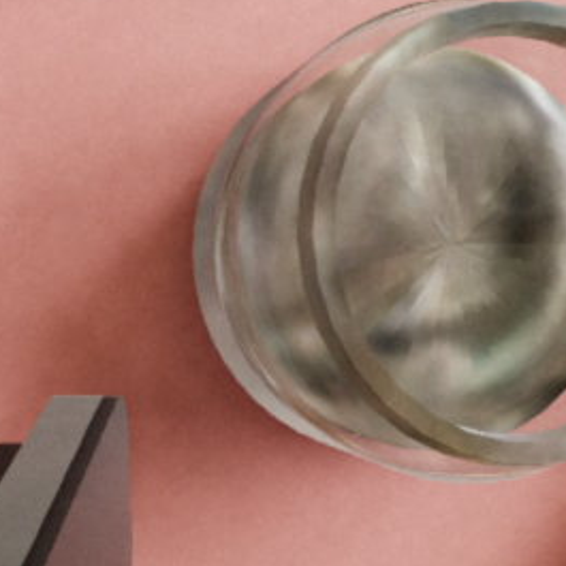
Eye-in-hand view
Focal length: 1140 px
estimated 3D distance, the glass jar @ column 336, row 381 to point column 16, row 261:
7.1 cm.
the glass jar @ column 336, row 381 z distance from camera:
16.4 cm.
sensor-to-point column 537, row 99 distance:
20.0 cm.
estimated depth of point column 479, row 13:
15.9 cm.
camera depth of point column 511, row 139:
19.6 cm.
